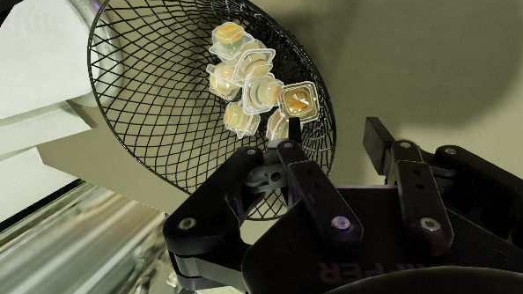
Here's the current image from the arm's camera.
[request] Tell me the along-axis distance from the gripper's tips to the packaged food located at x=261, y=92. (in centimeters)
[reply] 7.1cm ahead.
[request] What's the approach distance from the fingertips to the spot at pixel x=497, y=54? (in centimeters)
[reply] Looks like 5.1cm.
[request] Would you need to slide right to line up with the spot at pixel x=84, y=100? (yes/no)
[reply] no
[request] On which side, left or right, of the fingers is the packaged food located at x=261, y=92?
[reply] I'd say left.
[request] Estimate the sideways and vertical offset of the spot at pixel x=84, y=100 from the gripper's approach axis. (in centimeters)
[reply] Move 32.4cm to the left and 4.3cm down.
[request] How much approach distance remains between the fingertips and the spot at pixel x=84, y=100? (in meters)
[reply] About 0.177m.
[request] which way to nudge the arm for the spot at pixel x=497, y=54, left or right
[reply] That's right.
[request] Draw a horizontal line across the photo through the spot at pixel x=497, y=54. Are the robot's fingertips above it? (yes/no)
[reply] No.
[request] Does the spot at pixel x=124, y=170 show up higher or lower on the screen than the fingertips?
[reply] The spot at pixel x=124, y=170 is lower in the camera image.
